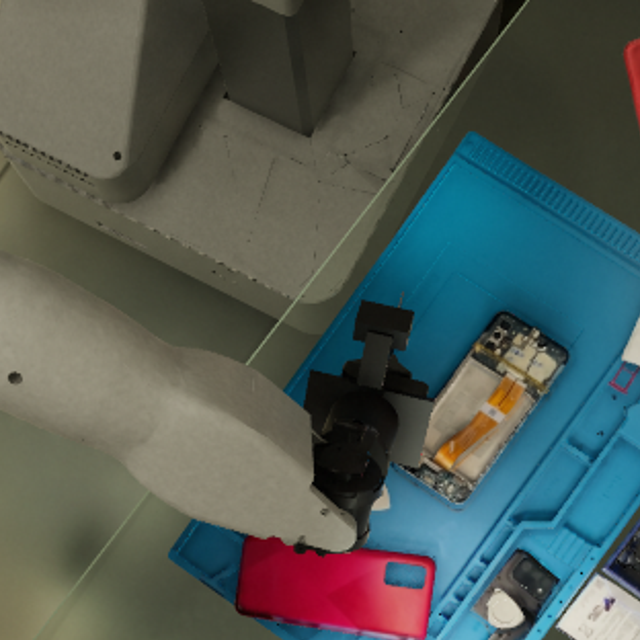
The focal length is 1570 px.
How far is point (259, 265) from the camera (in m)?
1.933
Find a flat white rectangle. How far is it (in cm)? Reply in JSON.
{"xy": [630, 628], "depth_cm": 132.8}
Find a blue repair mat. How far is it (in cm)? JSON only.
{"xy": [577, 286], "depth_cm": 136.8}
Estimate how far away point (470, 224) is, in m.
1.390
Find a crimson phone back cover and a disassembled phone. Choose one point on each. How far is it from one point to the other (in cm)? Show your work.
Crimson phone back cover: at (403, 616), depth ≈ 135.6 cm
Disassembled phone: at (499, 409), depth ≈ 136.2 cm
Gap across the image ≈ 19.8 cm
Depth gap = 136.2 - 135.6 = 0.6 cm
Distance = sqrt(gap across the image^2 + depth gap^2) = sqrt(19.8^2 + 0.6^2) = 19.8 cm
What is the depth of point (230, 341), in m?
2.178
